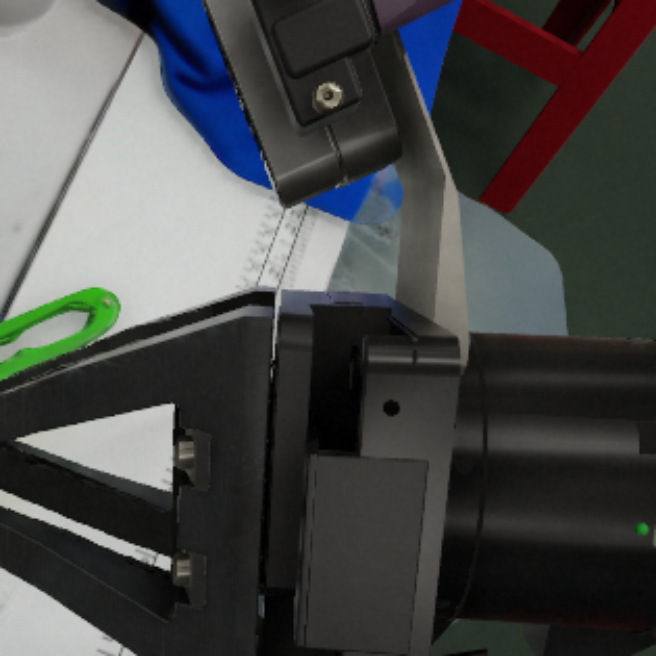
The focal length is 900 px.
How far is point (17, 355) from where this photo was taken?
33.3cm

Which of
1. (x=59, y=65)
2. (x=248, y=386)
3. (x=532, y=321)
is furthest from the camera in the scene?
(x=532, y=321)

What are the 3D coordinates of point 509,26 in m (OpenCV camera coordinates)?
(0.226, -0.386, 1.314)

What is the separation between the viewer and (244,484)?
0.458ft

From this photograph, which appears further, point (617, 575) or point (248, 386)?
point (617, 575)

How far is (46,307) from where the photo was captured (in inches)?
13.62

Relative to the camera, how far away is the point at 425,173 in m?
0.172

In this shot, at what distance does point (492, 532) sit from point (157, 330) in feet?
0.271

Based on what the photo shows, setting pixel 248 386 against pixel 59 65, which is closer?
pixel 248 386

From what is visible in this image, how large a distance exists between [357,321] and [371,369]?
0.036 m

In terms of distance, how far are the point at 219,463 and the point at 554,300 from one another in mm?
757

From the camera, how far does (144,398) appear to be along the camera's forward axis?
14.4 centimetres

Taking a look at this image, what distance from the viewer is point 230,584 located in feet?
0.464

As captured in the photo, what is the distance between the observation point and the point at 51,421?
0.496 feet

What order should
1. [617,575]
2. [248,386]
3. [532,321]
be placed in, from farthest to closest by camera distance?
[532,321]
[617,575]
[248,386]

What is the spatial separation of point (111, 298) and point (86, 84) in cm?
11.0

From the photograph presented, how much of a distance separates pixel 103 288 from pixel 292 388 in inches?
9.32

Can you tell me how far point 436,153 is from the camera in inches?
6.15

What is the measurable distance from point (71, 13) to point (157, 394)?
1.085 feet

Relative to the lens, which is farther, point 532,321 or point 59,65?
point 532,321

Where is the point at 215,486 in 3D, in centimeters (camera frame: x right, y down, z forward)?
(-1.8, 2.5, 14.1)

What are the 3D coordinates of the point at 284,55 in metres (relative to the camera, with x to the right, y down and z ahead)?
(-0.008, -0.040, 0.144)

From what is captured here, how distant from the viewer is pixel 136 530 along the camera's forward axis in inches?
7.77
